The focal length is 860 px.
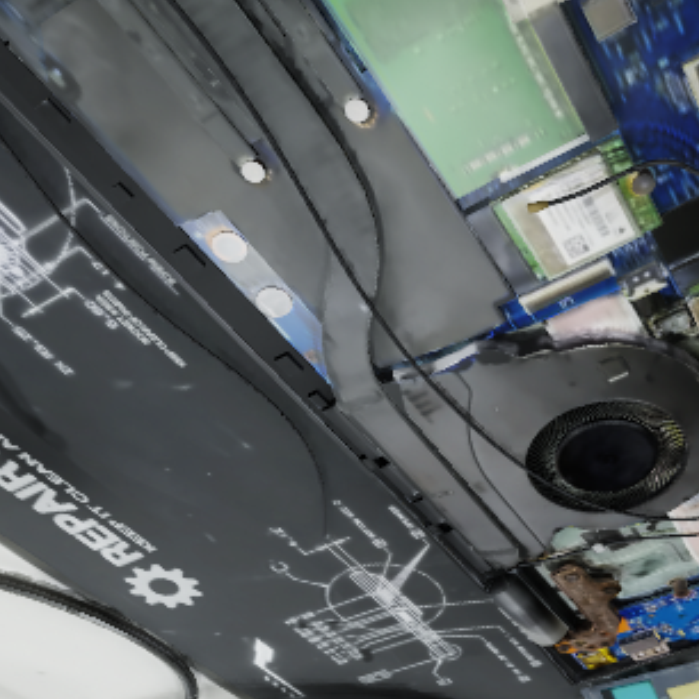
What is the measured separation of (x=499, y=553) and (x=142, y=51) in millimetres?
156

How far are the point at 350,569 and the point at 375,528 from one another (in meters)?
0.024

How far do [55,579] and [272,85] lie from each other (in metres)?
0.210

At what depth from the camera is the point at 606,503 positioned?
0.226 meters

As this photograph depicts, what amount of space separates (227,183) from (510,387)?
0.252ft

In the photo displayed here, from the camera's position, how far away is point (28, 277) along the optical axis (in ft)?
0.727

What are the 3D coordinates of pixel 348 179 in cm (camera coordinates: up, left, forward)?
(3.3, -0.1, 17.2)

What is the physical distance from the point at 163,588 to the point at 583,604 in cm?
14.2

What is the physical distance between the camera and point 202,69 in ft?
0.537

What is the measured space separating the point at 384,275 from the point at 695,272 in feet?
0.218

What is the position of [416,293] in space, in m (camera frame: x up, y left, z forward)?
(0.012, -0.015, 0.189)

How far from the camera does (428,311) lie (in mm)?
192

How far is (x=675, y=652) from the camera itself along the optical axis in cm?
26.8

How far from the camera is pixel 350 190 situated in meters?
0.173

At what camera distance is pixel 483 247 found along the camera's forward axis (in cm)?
17.9

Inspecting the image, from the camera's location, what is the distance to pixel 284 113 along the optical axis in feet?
0.541

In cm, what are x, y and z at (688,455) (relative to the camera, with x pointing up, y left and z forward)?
(-2.7, -8.7, 20.9)

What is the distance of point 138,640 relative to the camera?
0.319 metres
